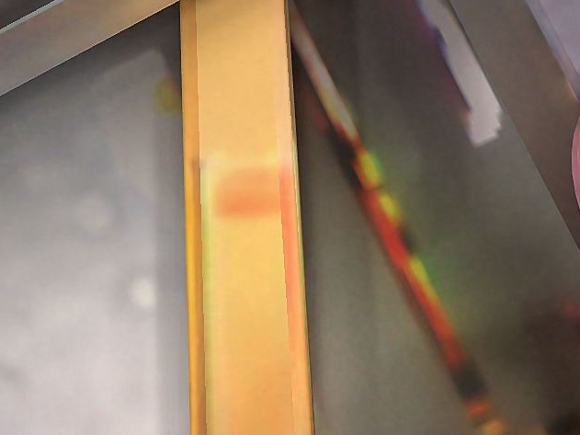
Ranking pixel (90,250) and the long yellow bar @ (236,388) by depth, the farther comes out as pixel (90,250).
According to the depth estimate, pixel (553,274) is 19 centimetres from the camera.
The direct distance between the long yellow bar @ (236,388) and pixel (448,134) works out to 9 centimetres.
